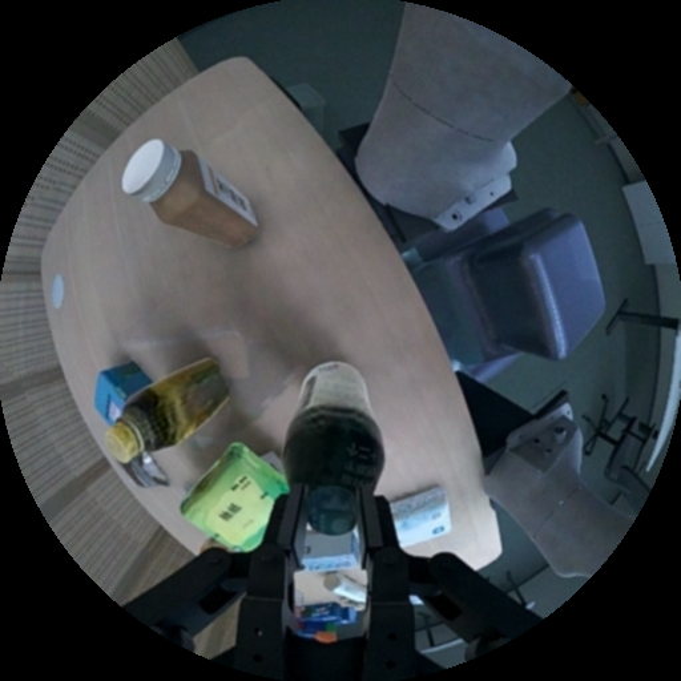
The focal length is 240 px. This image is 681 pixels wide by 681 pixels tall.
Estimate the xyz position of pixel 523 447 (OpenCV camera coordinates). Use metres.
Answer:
(0.288, 0.169, 0.270)

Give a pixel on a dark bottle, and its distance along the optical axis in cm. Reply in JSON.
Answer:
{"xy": [334, 426], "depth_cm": 12.1}

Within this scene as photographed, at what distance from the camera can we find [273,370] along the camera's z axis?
10.81 inches

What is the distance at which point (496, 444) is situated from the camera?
296 mm

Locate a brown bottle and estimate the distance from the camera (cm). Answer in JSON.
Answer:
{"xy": [214, 221], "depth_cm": 16.8}

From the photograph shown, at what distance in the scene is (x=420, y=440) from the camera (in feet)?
0.96

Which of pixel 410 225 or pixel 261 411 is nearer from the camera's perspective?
pixel 410 225

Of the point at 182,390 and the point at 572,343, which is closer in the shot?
the point at 182,390

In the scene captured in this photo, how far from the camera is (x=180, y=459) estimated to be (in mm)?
296

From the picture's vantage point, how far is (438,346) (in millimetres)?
273

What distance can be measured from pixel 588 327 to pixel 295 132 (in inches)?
21.37

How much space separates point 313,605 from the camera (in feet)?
1.25

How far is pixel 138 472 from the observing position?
0.28 meters

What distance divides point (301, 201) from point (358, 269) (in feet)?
0.35

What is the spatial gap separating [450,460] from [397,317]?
23.3 centimetres

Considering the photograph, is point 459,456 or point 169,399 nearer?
point 169,399

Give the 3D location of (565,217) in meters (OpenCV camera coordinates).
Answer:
(0.374, -0.204, 0.228)

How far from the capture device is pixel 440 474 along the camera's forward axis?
304mm

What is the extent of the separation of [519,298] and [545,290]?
0.179 feet
